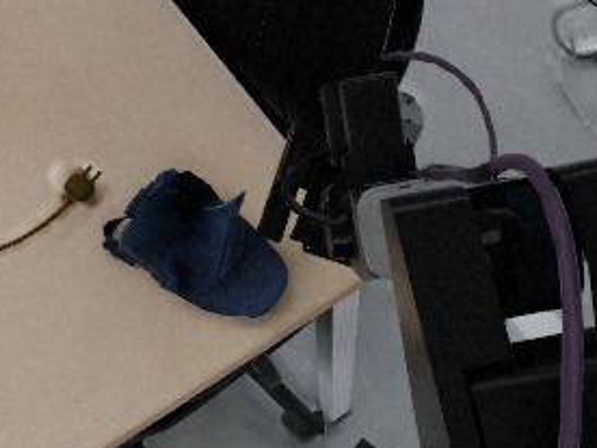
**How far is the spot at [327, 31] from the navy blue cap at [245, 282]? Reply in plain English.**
Somewhere around 345mm.

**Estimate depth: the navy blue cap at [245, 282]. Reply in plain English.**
That's 970mm.

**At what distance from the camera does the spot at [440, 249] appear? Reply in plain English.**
It's roughly 282mm from the lens.

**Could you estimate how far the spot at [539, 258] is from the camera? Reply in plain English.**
I'd estimate 312mm.

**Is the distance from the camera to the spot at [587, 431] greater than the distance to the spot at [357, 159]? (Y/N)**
N.

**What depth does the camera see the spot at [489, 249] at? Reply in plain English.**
303mm from the camera.

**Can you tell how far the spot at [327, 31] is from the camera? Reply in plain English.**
1054mm.

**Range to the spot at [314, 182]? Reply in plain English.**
Around 673mm.

